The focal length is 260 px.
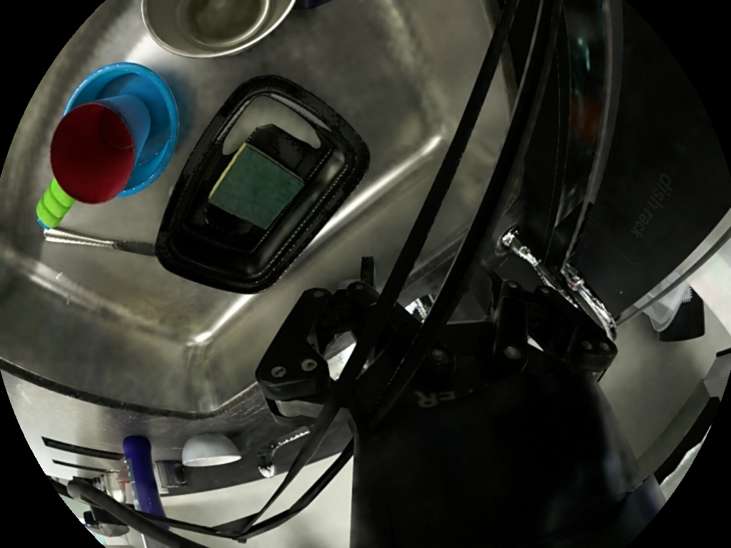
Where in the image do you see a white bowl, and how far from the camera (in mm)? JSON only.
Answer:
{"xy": [213, 450], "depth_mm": 314}

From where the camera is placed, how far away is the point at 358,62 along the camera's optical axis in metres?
0.200

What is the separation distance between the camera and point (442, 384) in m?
0.071

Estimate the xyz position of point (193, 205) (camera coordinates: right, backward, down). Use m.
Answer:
(-0.190, -0.237, -0.075)

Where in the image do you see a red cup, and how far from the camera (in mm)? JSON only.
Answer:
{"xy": [105, 168], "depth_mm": 130}

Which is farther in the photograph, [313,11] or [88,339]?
[88,339]

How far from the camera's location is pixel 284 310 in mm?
330

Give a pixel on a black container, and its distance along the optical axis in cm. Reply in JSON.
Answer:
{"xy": [215, 254], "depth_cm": 27.9}

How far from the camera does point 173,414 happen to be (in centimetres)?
26.9

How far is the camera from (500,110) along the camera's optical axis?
173 millimetres

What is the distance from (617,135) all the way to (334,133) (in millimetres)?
227

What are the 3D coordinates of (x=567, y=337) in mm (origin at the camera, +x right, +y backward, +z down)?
(99, -98, 31)

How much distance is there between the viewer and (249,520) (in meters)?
0.088

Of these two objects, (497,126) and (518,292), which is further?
(497,126)

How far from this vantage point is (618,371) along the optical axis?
204 mm

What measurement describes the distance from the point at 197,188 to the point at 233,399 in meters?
0.283

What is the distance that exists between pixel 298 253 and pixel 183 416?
0.307m

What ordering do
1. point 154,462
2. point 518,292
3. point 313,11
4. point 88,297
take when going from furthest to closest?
point 154,462 > point 88,297 > point 313,11 > point 518,292

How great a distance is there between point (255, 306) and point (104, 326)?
0.244m

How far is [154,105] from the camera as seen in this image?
0.143 metres
